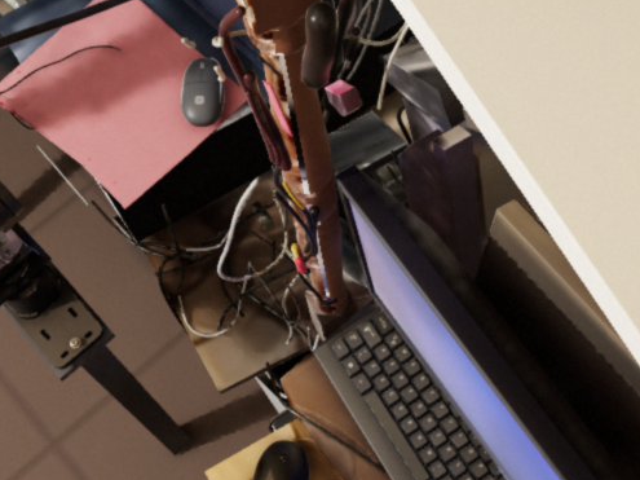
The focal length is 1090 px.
<question>How far off is the screen at (x=541, y=474) from whoever took this picture?
(a) 206 centimetres
(b) 141 centimetres
(c) 96 centimetres</question>
<answer>c</answer>
<question>If you measured from the camera, how much farther would the black mouse at (x=286, y=463) be than the spot at pixel (x=242, y=7)?
(a) 55 centimetres
(b) 101 centimetres</question>
<answer>a</answer>
<question>Camera-to-pink mouse mat at (x=135, y=127) range?
(a) 138 centimetres
(b) 65 centimetres
(c) 296 centimetres</question>
<answer>a</answer>
<question>Okay, how far behind the spot at pixel (x=613, y=205) does the spot at pixel (x=511, y=317) sit?
(a) 61 centimetres
(b) 37 centimetres</question>
<answer>a</answer>
<question>Let me know the depth of the spot at pixel (x=499, y=426).
(a) 101 centimetres
(b) 347 centimetres
(c) 641 centimetres
(d) 188 centimetres</question>
<answer>a</answer>
<question>Which one is deeper in the image, the spot at pixel (x=476, y=294) or the spot at pixel (x=75, y=123)?
(a) the spot at pixel (x=75, y=123)
(b) the spot at pixel (x=476, y=294)</question>
<answer>a</answer>
